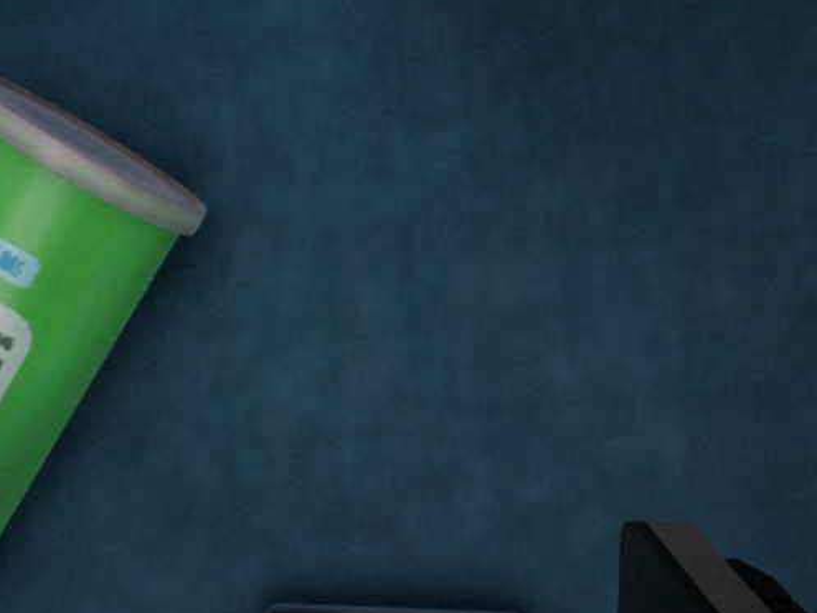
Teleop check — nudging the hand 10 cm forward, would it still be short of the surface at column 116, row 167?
yes
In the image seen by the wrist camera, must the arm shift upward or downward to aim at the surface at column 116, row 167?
up
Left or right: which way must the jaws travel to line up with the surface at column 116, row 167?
left
